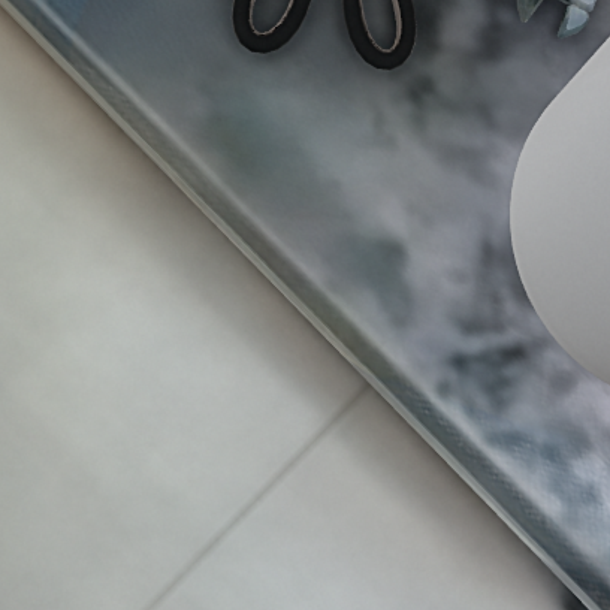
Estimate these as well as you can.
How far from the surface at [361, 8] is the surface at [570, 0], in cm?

12.6

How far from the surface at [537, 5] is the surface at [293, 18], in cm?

14.5

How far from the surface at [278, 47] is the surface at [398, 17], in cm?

7.2

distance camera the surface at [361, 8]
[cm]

53.5

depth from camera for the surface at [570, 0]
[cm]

54.9

